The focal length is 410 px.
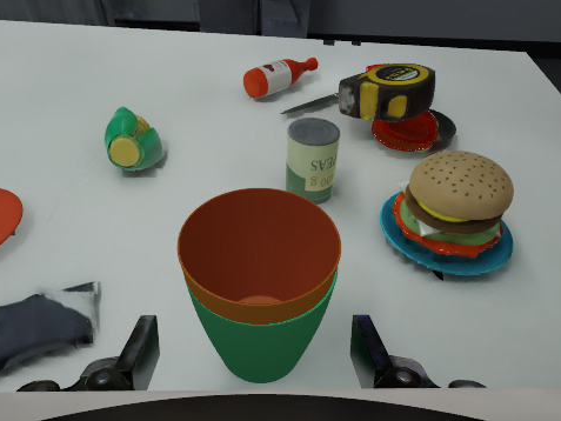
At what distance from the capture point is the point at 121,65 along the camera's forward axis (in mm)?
576

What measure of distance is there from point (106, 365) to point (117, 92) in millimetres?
445

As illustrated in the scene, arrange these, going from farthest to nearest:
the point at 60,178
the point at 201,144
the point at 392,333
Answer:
the point at 201,144 > the point at 60,178 > the point at 392,333

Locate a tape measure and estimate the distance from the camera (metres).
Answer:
(408, 91), 0.395 metres

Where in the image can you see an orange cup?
(278, 268)

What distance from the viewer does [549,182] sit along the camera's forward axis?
15.83 inches

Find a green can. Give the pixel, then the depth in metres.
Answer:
(314,156), 0.331 metres

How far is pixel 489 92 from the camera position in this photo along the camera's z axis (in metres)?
0.543

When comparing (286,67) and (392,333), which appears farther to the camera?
(286,67)

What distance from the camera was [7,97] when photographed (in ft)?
1.627

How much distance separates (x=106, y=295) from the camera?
283 mm

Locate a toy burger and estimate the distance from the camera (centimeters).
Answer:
(474, 200), 28.1 centimeters

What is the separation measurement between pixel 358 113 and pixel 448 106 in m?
0.153

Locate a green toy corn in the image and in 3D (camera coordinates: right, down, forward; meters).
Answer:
(144,140), at (-0.127, -0.065, 0.377)

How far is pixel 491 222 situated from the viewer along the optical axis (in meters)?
0.297

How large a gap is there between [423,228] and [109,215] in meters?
0.252

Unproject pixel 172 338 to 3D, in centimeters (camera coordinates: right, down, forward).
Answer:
(-7.0, 8.2, 26.2)

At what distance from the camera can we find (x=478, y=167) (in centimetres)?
29.3

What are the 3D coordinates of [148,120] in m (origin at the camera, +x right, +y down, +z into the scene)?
(-0.151, -0.103, 0.464)

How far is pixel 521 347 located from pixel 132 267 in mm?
268

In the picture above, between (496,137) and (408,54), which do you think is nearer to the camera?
(496,137)

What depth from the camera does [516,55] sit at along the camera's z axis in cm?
63.9
